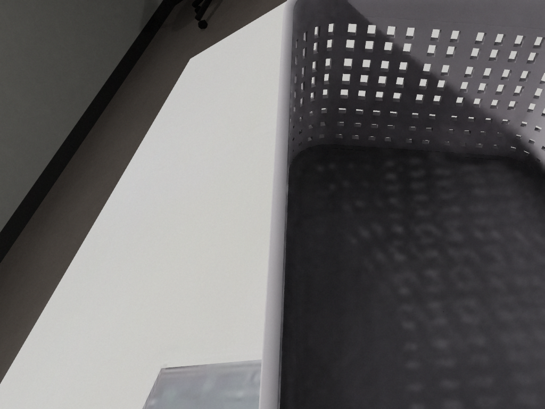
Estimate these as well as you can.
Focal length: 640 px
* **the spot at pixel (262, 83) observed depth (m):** 0.642
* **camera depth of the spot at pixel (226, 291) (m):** 0.441
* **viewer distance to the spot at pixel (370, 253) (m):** 0.169
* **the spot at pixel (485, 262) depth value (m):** 0.169
